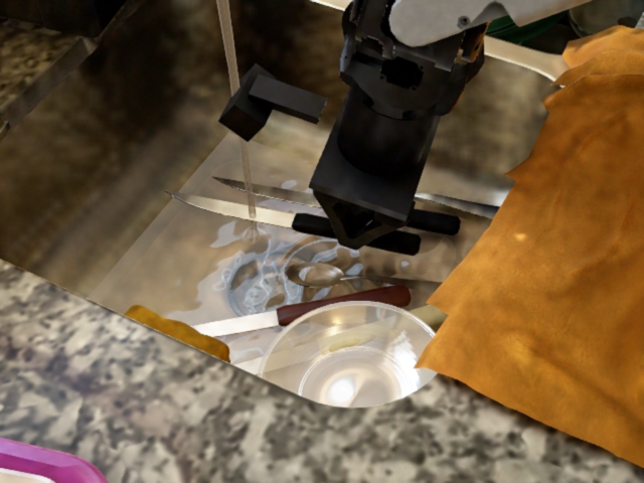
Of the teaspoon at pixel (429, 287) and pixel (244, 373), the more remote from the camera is the teaspoon at pixel (429, 287).
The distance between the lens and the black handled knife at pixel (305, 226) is 77 centimeters.
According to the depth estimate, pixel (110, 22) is 75 centimeters from the camera.
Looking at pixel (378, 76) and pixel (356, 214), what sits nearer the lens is pixel (378, 76).
